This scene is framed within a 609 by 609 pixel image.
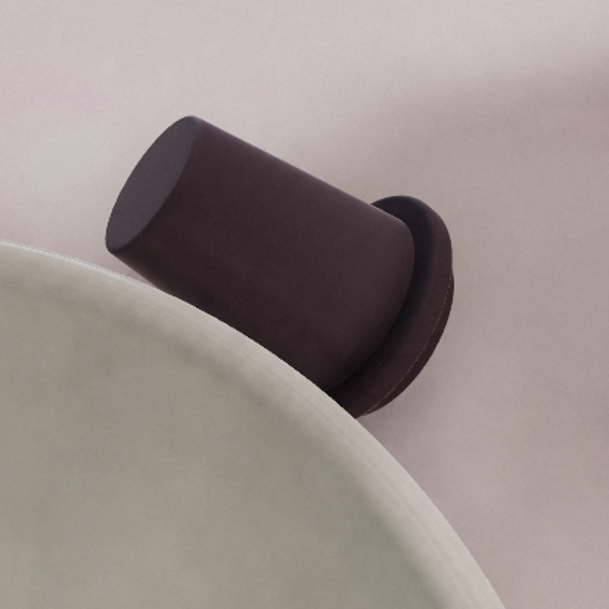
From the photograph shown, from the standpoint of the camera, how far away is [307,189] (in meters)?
0.143

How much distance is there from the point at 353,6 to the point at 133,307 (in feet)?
0.630

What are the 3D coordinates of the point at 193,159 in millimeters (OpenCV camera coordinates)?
(-14, -18, 134)

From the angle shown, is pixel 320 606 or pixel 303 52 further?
pixel 303 52

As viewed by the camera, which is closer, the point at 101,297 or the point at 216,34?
the point at 101,297

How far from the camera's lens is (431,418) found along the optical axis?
0.168 metres

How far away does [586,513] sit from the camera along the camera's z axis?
0.525ft

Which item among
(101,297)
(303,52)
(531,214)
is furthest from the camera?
(303,52)

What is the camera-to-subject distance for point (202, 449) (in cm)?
7.4

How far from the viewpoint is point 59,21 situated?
230 millimetres

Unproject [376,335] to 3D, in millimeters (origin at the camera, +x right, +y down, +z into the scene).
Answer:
(10, 4, 144)

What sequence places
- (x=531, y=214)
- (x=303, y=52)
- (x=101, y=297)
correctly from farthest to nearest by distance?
1. (x=303, y=52)
2. (x=531, y=214)
3. (x=101, y=297)

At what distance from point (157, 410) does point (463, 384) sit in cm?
10.5

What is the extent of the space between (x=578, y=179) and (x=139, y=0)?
106 millimetres

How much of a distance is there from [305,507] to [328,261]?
0.243 ft

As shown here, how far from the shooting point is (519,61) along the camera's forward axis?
23.7cm

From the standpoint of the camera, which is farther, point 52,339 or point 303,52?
point 303,52

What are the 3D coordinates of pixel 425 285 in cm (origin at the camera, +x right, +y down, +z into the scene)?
(1.6, -0.3, 14.3)

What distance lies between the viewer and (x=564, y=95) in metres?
0.229

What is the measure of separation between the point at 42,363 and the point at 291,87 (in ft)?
0.510

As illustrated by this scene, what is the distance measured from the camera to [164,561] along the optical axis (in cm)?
8.5

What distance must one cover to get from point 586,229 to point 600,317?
0.075 feet

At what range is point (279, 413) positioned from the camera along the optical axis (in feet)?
0.220
